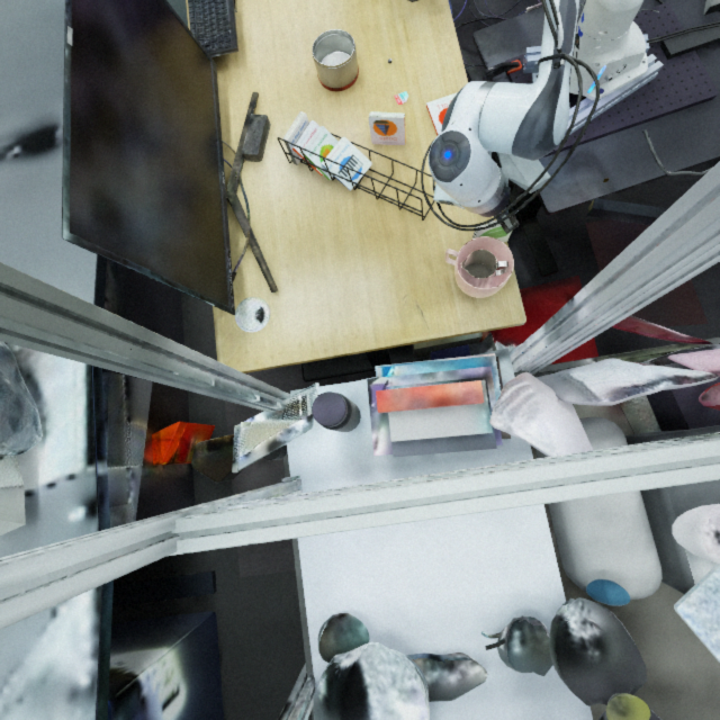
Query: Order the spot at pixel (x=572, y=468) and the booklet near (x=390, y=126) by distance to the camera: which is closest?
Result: the spot at pixel (x=572, y=468)
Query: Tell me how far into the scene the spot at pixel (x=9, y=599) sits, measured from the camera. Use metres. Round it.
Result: 0.30 m
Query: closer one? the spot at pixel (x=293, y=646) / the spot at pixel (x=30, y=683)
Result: the spot at pixel (x=30, y=683)
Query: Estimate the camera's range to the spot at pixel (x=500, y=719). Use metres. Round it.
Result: 0.93 m
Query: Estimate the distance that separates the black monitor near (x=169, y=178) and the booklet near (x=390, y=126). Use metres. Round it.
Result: 0.55 m
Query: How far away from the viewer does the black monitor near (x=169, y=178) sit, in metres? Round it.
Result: 0.90 m
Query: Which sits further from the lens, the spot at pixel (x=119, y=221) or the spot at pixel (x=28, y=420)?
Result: the spot at pixel (x=28, y=420)
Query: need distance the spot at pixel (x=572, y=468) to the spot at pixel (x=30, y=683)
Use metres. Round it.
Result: 1.33 m
